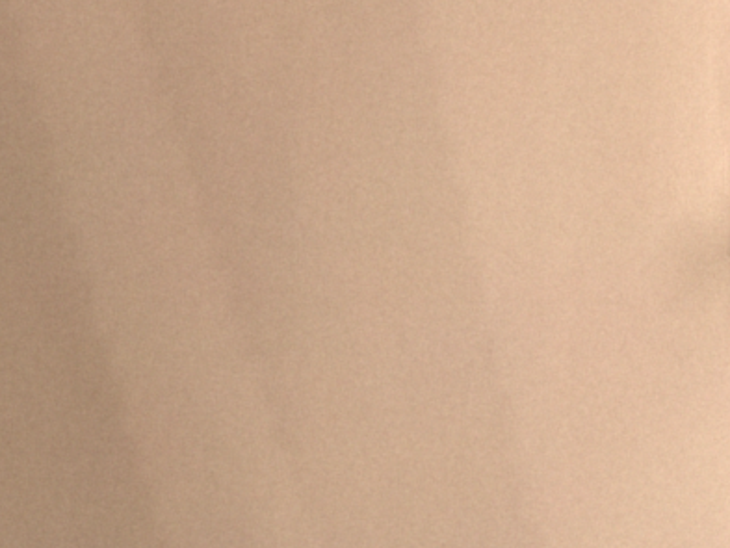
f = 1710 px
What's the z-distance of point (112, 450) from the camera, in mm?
Around 91mm

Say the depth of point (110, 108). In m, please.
Around 0.089m

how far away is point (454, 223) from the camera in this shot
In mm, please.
Around 92mm

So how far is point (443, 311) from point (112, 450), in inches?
Around 0.7in

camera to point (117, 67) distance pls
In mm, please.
Around 89mm

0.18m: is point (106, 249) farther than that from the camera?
No

